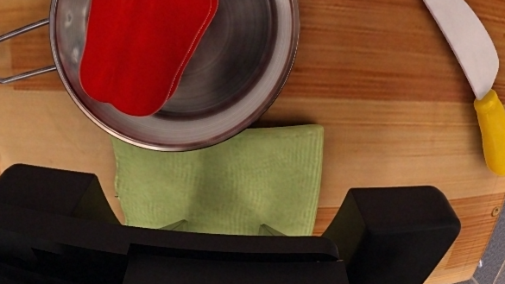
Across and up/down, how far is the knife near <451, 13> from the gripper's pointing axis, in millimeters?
right 111, up 105

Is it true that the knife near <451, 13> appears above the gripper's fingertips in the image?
yes

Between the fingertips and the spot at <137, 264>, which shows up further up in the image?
the fingertips

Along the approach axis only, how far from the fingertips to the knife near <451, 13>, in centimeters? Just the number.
3.4

